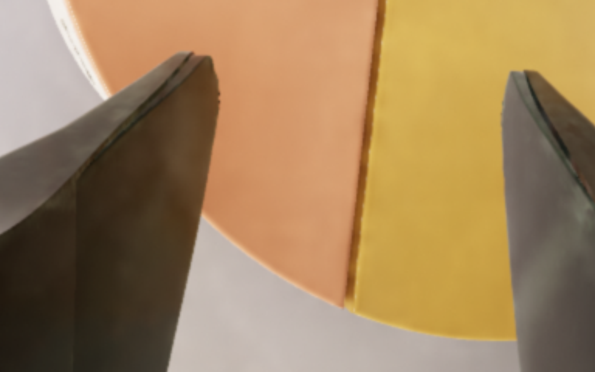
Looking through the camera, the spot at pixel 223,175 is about 0.210 m away.
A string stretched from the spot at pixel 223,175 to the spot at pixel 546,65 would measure 0.082 m.
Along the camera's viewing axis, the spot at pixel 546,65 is 0.226 m out.
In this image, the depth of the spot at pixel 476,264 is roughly 0.231 m.
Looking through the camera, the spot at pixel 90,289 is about 0.107 m away.
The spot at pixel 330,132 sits 0.215 m from the camera.
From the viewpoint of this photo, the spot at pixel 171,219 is 0.134 m away.
